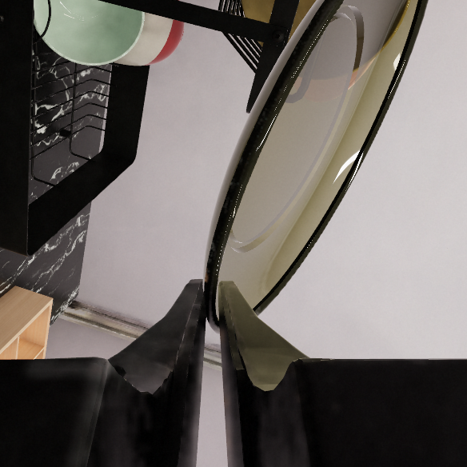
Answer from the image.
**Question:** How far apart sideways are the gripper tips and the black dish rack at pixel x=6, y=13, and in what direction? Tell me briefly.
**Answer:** Roughly 14.6 cm to the left.

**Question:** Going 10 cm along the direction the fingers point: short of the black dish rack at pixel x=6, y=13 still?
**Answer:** yes

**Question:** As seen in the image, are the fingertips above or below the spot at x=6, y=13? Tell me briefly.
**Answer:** In the image, the fingertips are below the spot at x=6, y=13.

